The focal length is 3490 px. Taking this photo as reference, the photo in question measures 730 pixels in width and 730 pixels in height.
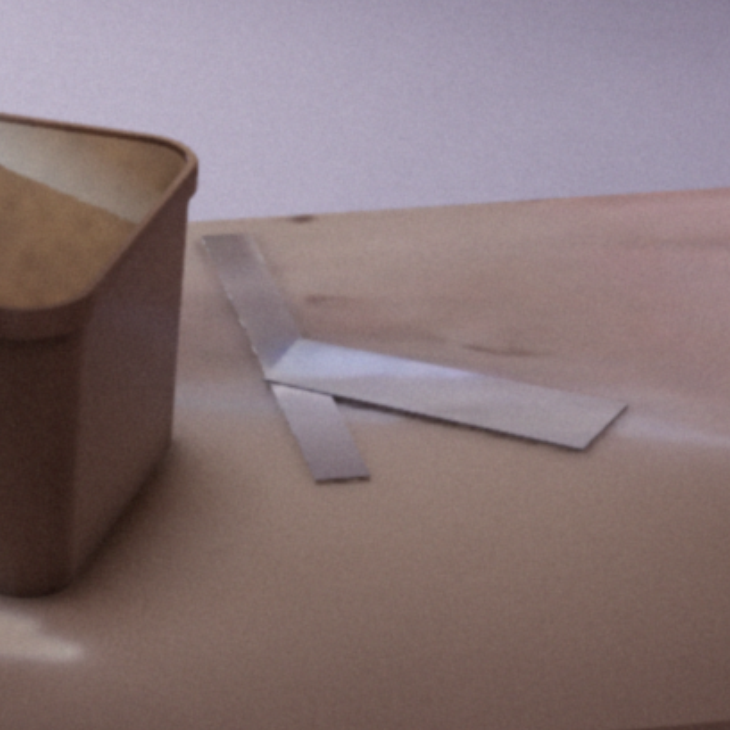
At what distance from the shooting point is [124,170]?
6.102 ft

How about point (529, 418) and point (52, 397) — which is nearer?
point (52, 397)

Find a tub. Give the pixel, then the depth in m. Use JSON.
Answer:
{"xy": [24, 336], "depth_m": 1.664}

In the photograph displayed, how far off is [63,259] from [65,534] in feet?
0.687

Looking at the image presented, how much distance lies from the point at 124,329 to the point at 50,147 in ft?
0.503

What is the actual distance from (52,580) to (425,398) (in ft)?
0.952

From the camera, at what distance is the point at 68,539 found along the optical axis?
1.742 m

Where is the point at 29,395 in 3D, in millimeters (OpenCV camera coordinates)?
(-162, 15, 1686)

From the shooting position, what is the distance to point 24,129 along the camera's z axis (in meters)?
1.867

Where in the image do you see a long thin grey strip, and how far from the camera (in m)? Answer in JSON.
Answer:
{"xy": [234, 250], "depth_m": 2.113}

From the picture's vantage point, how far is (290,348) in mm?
1993

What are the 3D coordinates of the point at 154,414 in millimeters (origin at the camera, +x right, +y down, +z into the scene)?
(-112, 27, 1849)

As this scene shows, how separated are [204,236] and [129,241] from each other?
0.399 m

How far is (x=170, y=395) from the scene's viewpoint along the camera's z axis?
187.3 cm

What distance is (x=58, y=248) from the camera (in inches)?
74.37

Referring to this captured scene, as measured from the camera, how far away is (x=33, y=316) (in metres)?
1.660

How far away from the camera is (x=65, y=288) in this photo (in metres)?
1.897

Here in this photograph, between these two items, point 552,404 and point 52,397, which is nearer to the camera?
point 52,397

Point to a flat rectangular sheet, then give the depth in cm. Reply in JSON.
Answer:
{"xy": [527, 416], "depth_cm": 193.1}
